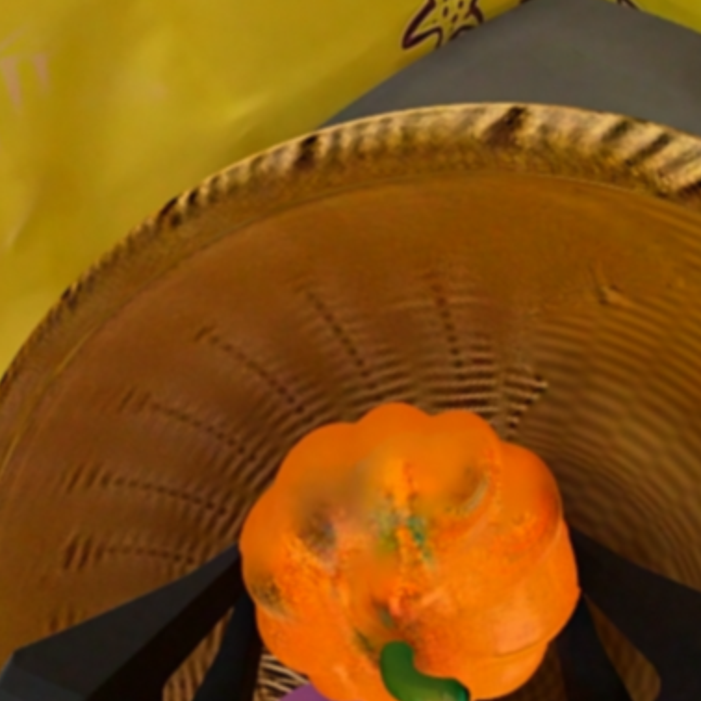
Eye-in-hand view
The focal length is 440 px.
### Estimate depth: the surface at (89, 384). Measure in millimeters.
It's roughly 93 millimeters from the lens.

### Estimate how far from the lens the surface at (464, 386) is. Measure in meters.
Close to 0.145 meters.

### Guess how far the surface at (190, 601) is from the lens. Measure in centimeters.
Approximately 6.6 centimeters.

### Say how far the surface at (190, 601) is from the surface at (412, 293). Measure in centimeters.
About 9.2 centimeters.

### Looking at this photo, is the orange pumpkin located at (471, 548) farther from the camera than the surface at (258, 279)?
no

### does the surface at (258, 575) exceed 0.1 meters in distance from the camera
no

